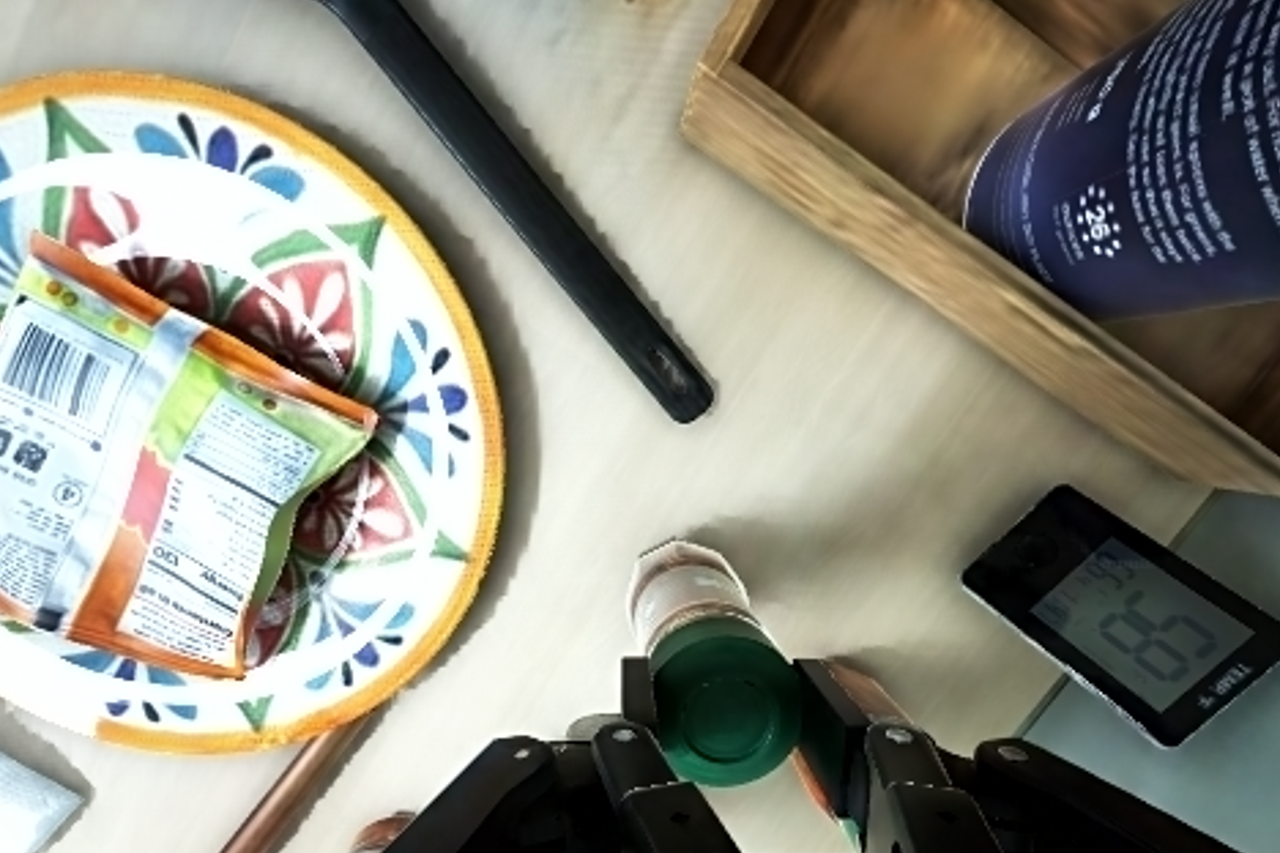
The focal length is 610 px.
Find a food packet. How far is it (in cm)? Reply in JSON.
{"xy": [108, 386], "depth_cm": 21.9}
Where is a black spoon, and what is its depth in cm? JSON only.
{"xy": [378, 39], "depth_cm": 21.6}
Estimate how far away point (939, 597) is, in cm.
27.9
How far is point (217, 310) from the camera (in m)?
0.24
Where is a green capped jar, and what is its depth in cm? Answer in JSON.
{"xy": [668, 583], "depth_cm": 20.6}
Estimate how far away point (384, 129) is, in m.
0.24
